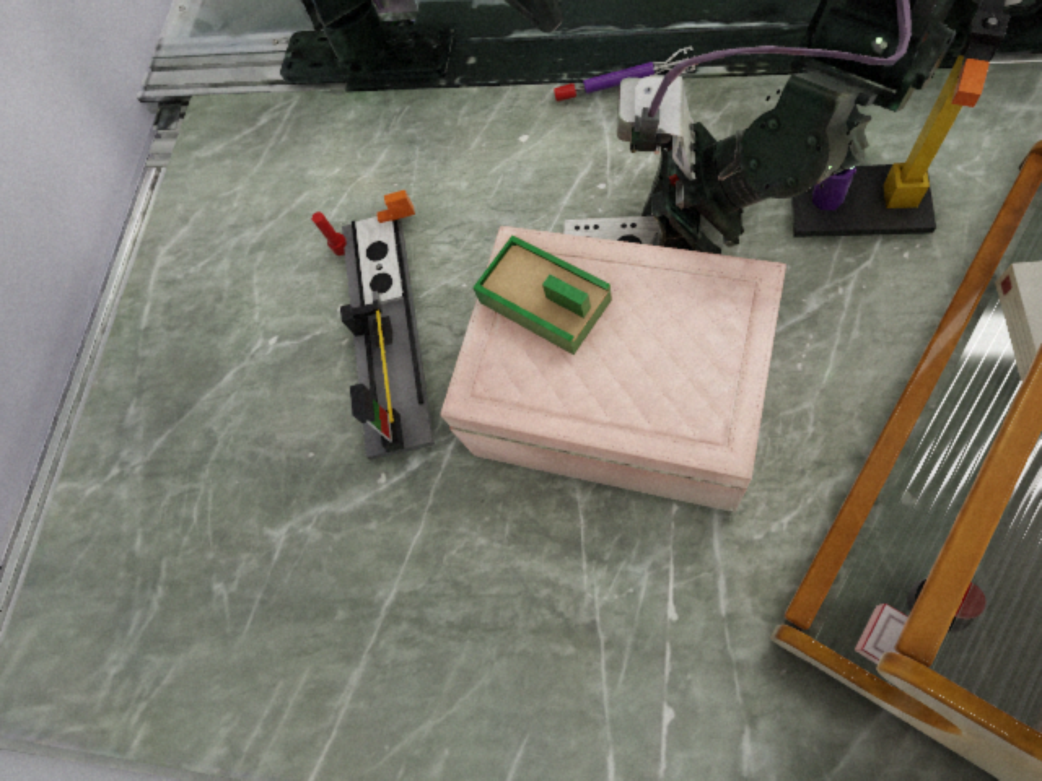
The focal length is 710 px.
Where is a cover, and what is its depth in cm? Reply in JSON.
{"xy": [549, 285], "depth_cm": 51.2}
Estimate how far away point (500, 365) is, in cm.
54.4
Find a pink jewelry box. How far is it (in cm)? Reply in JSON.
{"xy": [616, 417], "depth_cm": 51.2}
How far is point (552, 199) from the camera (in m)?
0.719
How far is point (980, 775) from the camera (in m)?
0.488
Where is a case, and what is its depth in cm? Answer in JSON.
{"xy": [502, 305], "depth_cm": 53.5}
